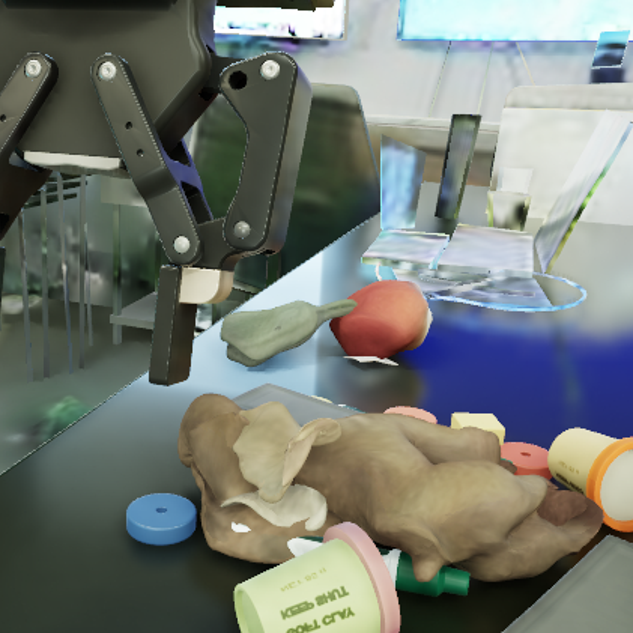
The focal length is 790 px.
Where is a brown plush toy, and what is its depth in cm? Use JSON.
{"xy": [447, 504], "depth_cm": 36.5}
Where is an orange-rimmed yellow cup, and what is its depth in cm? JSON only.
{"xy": [624, 493], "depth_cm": 43.6}
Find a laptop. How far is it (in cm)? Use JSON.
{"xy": [611, 130], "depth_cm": 105.3}
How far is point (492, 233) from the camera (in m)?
1.25
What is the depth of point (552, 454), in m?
0.47
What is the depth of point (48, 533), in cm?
41.2
